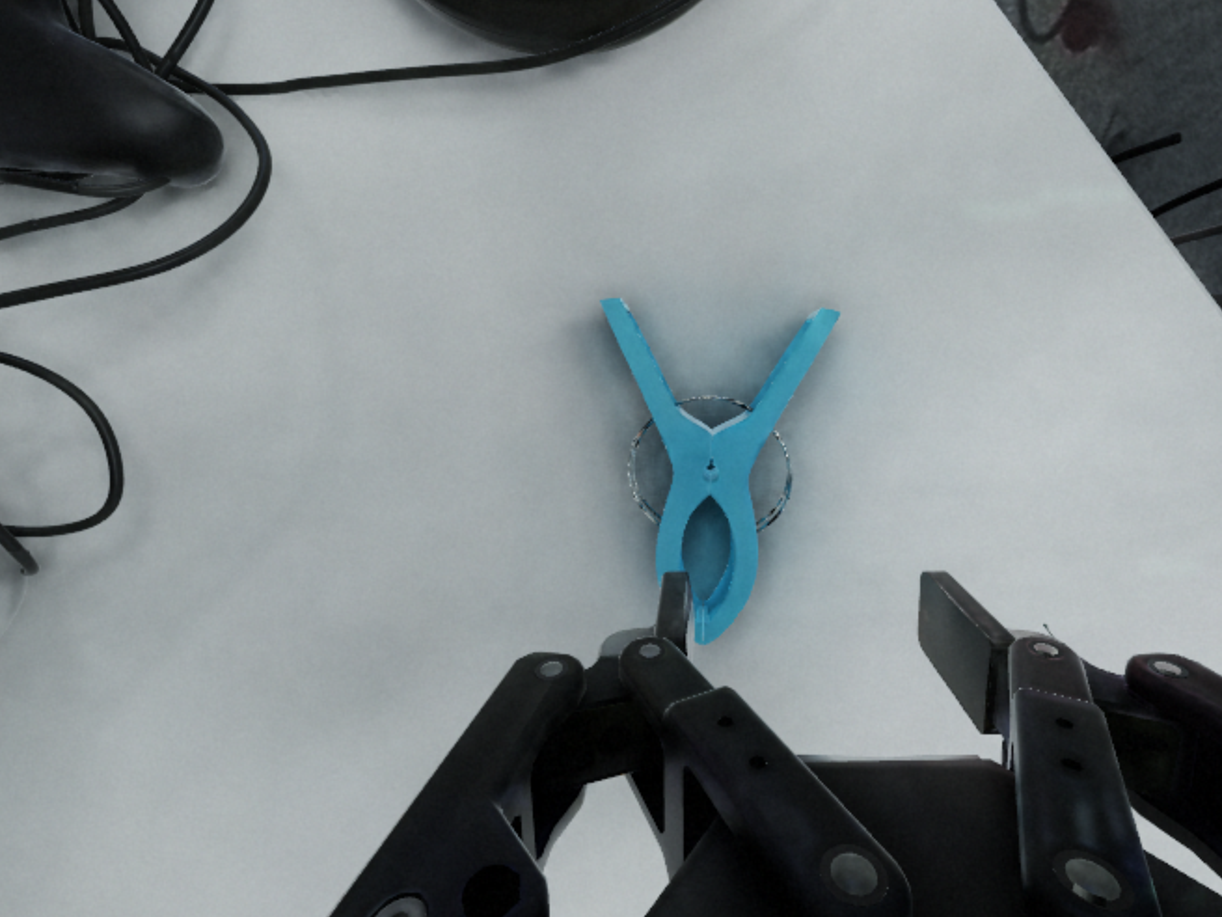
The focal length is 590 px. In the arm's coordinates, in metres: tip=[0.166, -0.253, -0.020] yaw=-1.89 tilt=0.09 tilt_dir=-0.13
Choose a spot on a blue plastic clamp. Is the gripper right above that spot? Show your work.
Blue plastic clamp: at (742, 437)
Going straight down, the gripper lands at: (773, 541)
Offset right in the image ≈ -0.013 m
Offset up in the image ≈ 0.042 m
Image right, in the arm's axes = (cos(yaw), sin(yaw)) = (cos(-1.89), sin(-1.89)) = (-0.314, -0.949)
Image up, in the arm's axes = (-sin(yaw), cos(yaw)) = (0.949, -0.314)
Move = offset right × image right + offset up × image up = -0.013 × (-0.314, -0.949) + 0.042 × (0.949, -0.314) = (0.044, -0.001) m
Goal = tip + move = (0.166, -0.253) + (0.044, -0.001) = (0.210, -0.254) m
Distance to move = √(0.044² + (-0.001)²) = 0.044 m
Lined up (within 0.02 m)? 0.044 ≥ 0.02, so no
